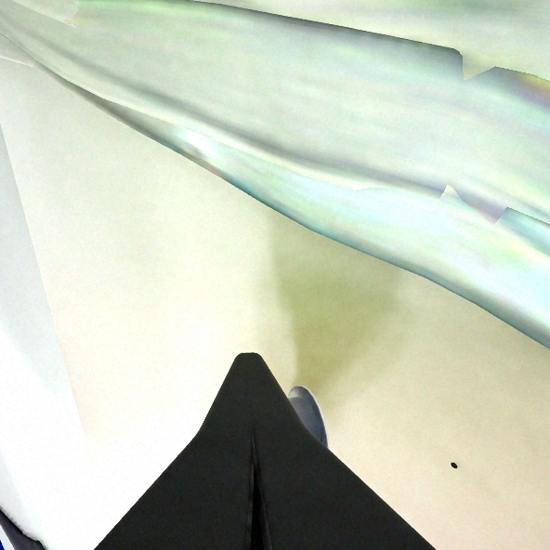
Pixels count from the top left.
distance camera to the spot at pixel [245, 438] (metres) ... 0.077
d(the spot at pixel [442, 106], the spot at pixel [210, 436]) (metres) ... 0.051
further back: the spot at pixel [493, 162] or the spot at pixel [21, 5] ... spot at pixel [21, 5]
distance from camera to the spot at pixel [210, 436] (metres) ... 0.078
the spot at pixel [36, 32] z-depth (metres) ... 0.112
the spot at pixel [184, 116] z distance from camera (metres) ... 0.089
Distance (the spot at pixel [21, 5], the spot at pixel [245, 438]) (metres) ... 0.091
